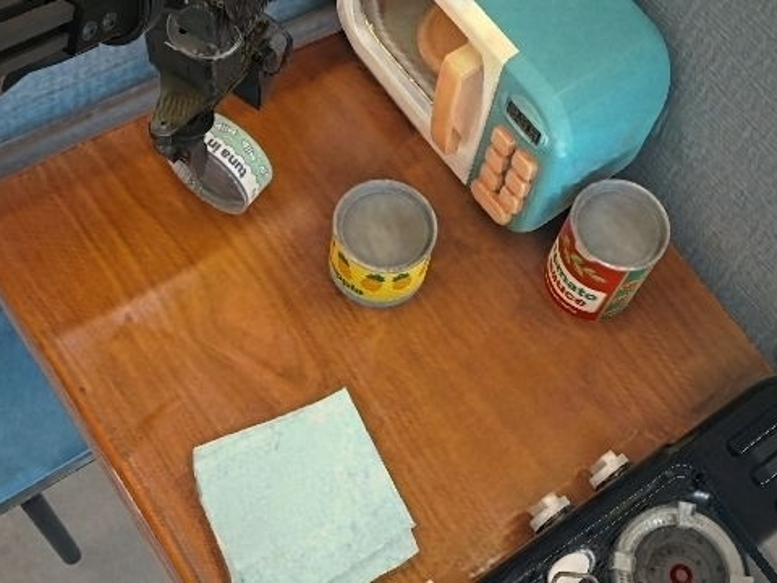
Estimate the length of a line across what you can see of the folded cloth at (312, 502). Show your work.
Real size ≈ 11.0 cm
Edges: (217, 540), (388, 473)
Size in pixels = sqrt((388 - 217)^2 + (540 - 473)^2) = 184 px
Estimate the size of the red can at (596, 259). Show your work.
Real size ≈ 10.2 cm
Edges: (563, 309), (644, 188)
Size in pixels = sqrt((644 - 563)^2 + (309 - 188)^2) = 146 px
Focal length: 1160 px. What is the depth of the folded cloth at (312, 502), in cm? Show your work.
Depth = focal length * real size / size in pixels = 1160 * 11.0 / 184 = 69.3 cm
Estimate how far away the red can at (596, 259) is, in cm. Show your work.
Depth = focal length * real size / size in pixels = 1160 * 10.2 / 146 = 81.0 cm
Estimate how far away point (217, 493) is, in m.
0.70
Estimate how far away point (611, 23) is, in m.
0.71
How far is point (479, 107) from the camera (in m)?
0.74
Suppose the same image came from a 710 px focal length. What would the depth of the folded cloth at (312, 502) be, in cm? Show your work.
Depth = focal length * real size / size in pixels = 710 * 11.0 / 184 = 42.4 cm
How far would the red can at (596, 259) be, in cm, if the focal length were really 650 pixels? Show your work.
Depth = focal length * real size / size in pixels = 650 * 10.2 / 146 = 45.4 cm
